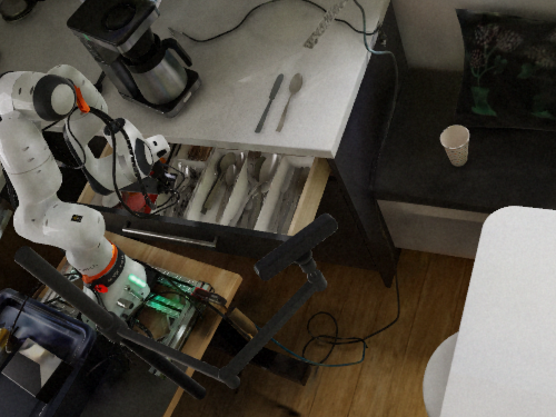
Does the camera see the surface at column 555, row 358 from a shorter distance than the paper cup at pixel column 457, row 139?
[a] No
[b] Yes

b

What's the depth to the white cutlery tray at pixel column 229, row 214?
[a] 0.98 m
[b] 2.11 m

b

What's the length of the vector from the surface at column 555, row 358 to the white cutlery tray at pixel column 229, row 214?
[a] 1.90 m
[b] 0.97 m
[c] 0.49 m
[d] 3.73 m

b

